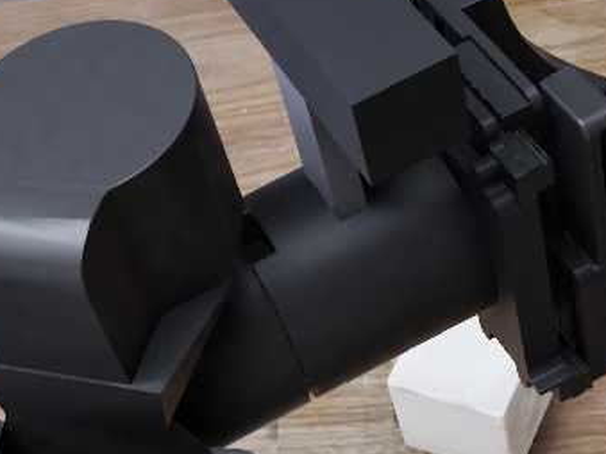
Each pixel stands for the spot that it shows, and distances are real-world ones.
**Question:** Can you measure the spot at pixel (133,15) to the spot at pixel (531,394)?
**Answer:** 361 millimeters

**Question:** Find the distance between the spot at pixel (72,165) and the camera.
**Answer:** 332 millimeters

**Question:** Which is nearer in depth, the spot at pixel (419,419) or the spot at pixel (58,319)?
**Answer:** the spot at pixel (58,319)

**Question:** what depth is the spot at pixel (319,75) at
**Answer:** 333 millimeters

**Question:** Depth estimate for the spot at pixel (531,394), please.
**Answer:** 645 millimeters

